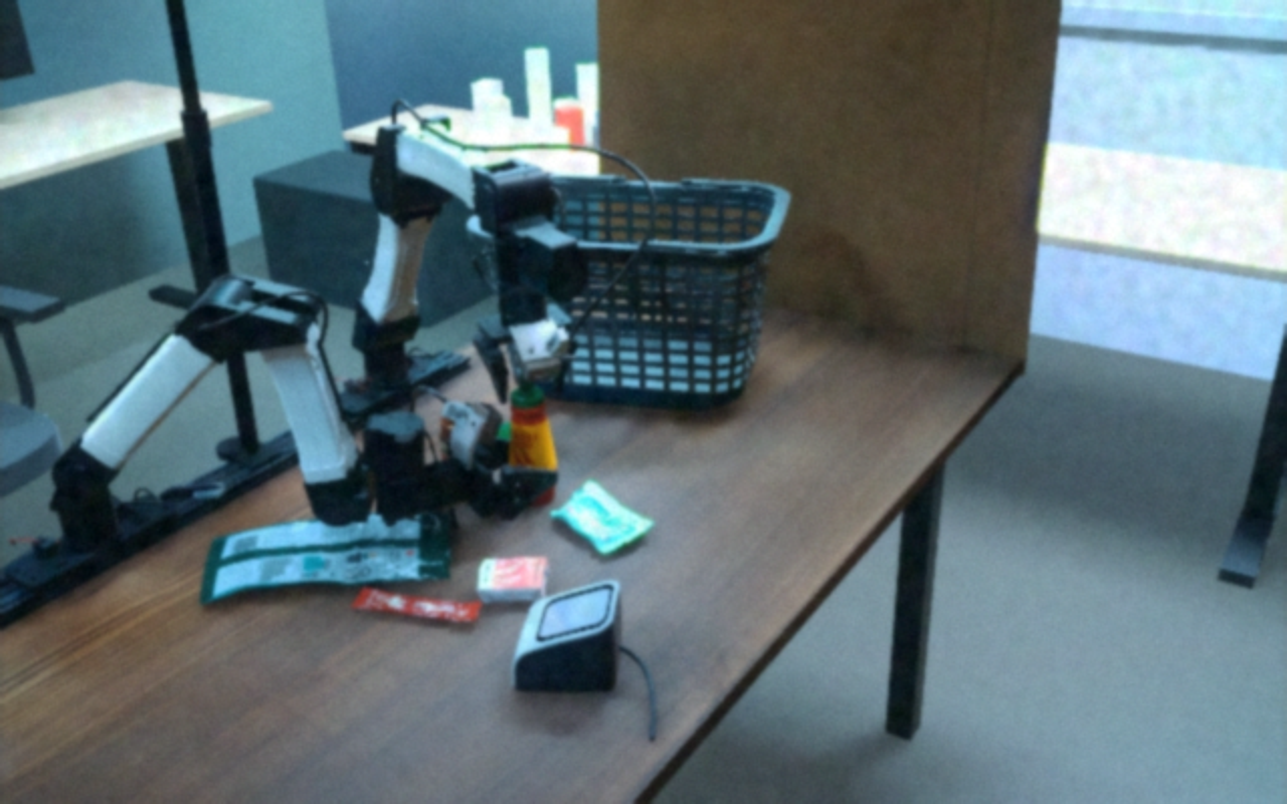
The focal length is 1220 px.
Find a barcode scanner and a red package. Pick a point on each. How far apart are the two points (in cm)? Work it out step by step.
Barcode scanner: pixel (584, 644), depth: about 120.5 cm
Red package: pixel (439, 610), depth: about 136.1 cm
Gap in the image plane: about 16.9 cm
Depth gap = 136.1 - 120.5 = 15.6 cm
Straight-line distance = sqrt(gap in the image plane^2 + depth gap^2) = sqrt(16.9^2 + 15.6^2) = 23.0 cm
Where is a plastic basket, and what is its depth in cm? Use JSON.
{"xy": [704, 366], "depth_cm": 172.2}
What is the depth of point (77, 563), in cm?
143.0
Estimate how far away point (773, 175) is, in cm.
204.5
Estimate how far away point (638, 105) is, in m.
2.138
